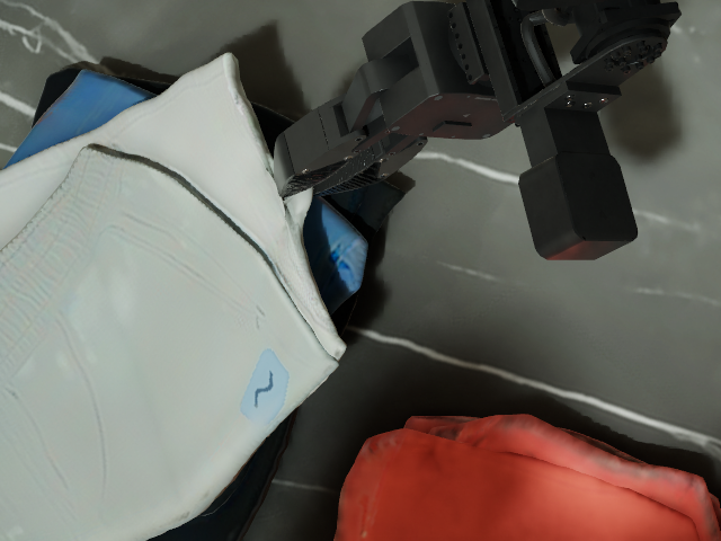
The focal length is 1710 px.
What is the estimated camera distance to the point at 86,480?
1012 millimetres

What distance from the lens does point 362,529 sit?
101.4 centimetres

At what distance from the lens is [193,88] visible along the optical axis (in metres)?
1.045

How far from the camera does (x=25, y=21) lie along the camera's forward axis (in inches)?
47.84

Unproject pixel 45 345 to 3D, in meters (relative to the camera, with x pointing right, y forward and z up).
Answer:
(-0.193, 1.048, -0.046)

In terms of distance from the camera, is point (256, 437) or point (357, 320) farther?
point (357, 320)

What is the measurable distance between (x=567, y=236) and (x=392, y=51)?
0.478 feet

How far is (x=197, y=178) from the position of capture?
1.037 metres

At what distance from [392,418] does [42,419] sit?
0.700ft

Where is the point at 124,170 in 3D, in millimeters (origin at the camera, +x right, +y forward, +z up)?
(-146, 1061, 62)

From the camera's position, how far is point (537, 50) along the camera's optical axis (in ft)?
2.805

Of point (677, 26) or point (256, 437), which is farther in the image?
point (677, 26)

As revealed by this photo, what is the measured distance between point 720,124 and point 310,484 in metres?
0.335

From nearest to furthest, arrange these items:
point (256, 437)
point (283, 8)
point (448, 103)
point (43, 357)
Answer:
point (448, 103) < point (256, 437) < point (43, 357) < point (283, 8)

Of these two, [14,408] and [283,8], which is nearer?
[14,408]

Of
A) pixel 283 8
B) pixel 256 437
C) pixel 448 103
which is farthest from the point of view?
pixel 283 8

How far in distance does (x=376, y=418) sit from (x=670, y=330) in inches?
7.40

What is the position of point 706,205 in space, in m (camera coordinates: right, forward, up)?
(0.209, 1.032, 0.039)

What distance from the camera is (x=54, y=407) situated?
1033 mm

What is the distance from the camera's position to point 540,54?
2.803 ft

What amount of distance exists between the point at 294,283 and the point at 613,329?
0.198 meters

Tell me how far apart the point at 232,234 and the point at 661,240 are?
25.9 centimetres

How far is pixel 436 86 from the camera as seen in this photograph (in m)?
0.863
